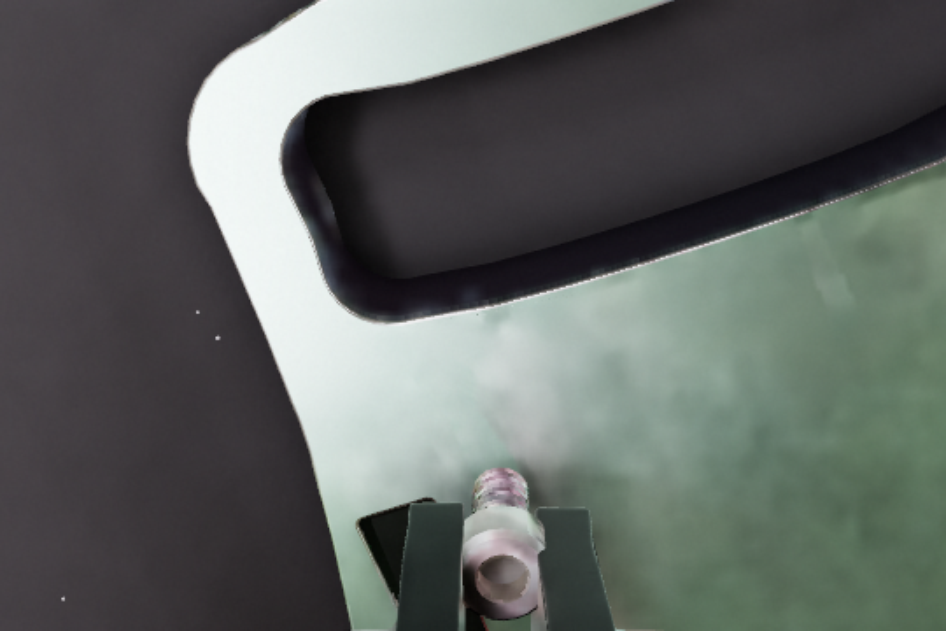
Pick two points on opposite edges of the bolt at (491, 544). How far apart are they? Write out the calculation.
True size ≈ 1.0 cm
Endpoints: (462, 544), (544, 544)
Size in the image = 544 − 462 = 82 px
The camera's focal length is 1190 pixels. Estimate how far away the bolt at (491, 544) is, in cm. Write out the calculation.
Depth = focal length × true size ÷ size in the image = 1190 × 1.0 ÷ 82 = 14.5 cm
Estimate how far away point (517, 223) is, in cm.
18.3
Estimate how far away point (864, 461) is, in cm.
17.3
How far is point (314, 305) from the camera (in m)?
0.165
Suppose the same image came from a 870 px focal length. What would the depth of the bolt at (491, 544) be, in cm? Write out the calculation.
Depth = focal length × true size ÷ size in the image = 870 × 1.0 ÷ 82 = 10.6 cm
